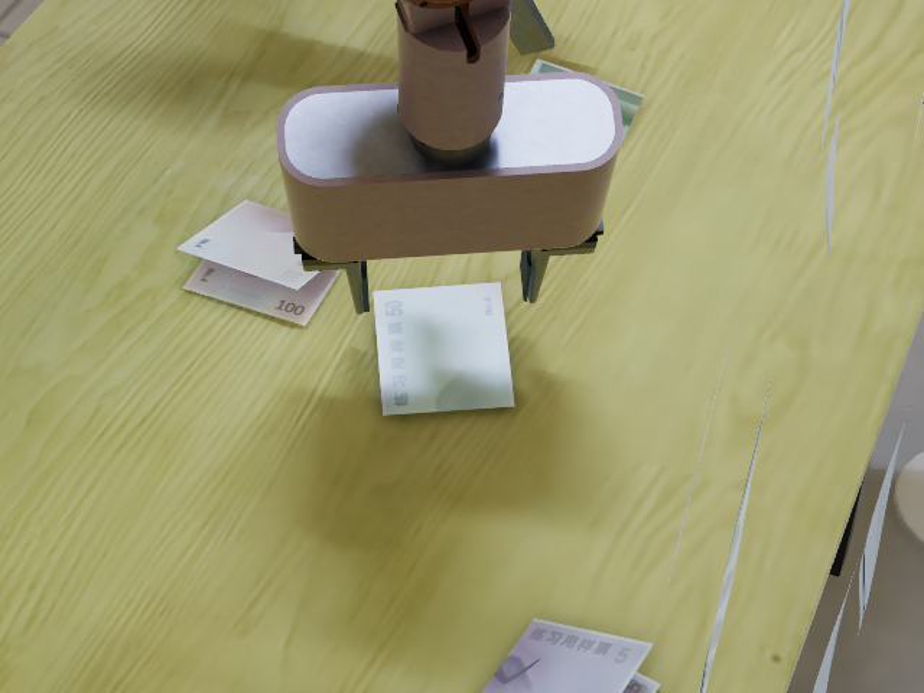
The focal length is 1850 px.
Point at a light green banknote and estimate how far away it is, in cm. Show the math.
Pixel: (467, 337)
Endpoints: (378, 353), (508, 344)
Apparent span = sqrt((508 - 378)**2 + (353 - 344)**2) = 130 px
Actual span ~ 6.8 cm
Depth = focal length * actual span / apparent span = 1850 * 6.8 / 130 = 96.8 cm
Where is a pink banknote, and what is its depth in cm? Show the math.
Pixel: (262, 257)
Endpoints: (192, 237), (334, 281)
Apparent span = sqrt((334 - 192)**2 + (281 - 237)**2) = 149 px
Actual span ~ 8.1 cm
Depth = focal length * actual span / apparent span = 1850 * 8.1 / 149 = 100.6 cm
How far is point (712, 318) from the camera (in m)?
0.995
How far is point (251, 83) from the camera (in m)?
1.129
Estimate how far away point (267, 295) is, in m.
1.005
